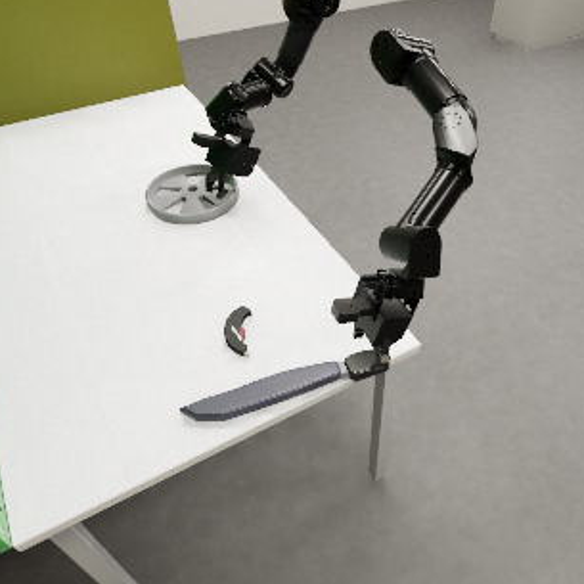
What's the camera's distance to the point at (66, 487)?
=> 1.08 m
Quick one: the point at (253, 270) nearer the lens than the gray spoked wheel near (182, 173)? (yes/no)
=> yes
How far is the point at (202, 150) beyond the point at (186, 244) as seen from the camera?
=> 0.38 m
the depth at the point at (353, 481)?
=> 1.78 m
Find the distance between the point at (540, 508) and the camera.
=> 1.64 m
